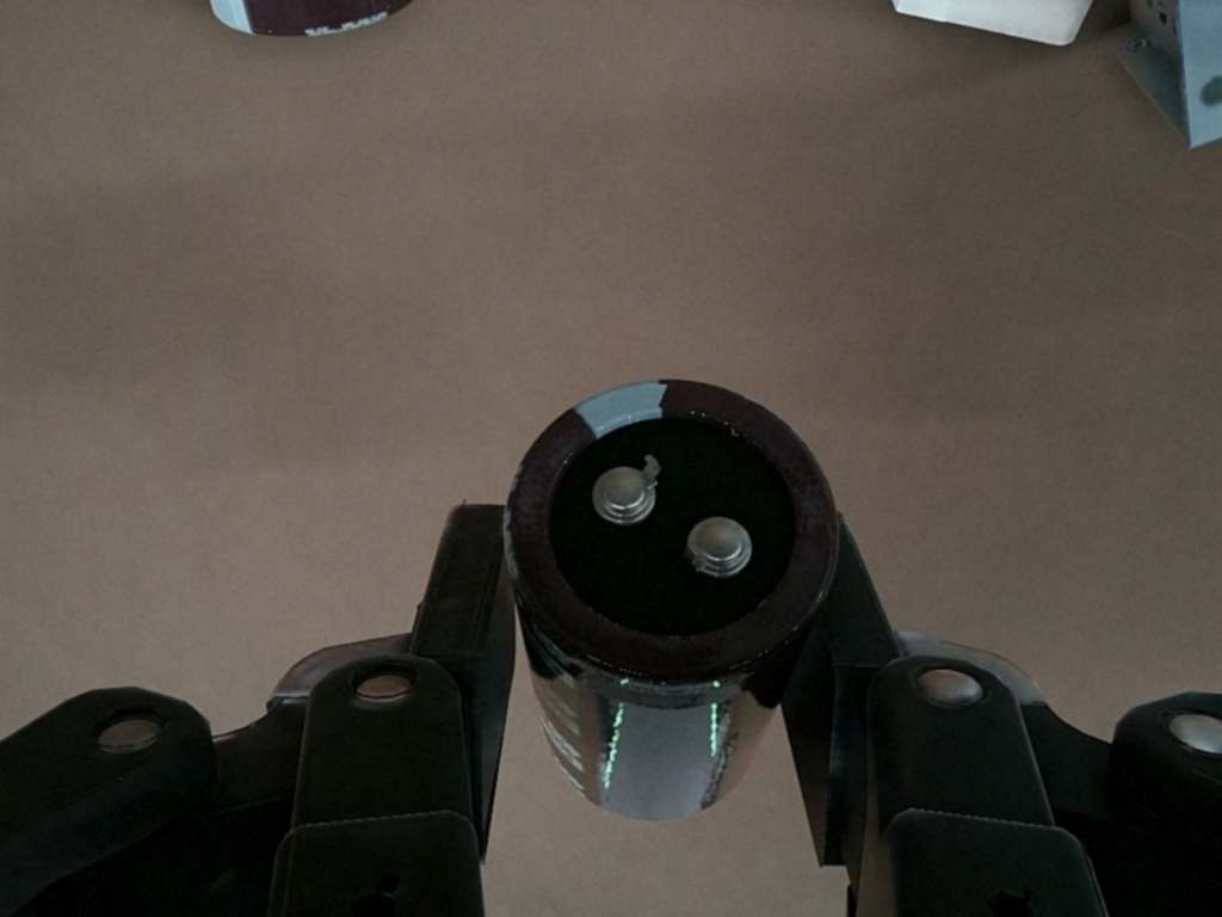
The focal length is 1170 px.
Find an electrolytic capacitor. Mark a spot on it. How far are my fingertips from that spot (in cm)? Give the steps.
Where the fingertips would meet: pixel (658, 590), depth ≈ 14.0 cm
Electrolytic capacitor: pixel (612, 551), depth ≈ 10.5 cm
Forward = object depth − fingertip depth = 10.5 − 14.0 = -3.5 cm
Right of the fingertips ≈ -0.6 cm
Down from the fingertips ≈ -0.7 cm
Total distance = √(forward² + right² + down²) = √((-3.5)² + (-0.6)² + (-0.7)²) = 3.6 cm
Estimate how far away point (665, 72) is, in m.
0.191
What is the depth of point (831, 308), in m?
0.222
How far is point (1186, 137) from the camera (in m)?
0.156
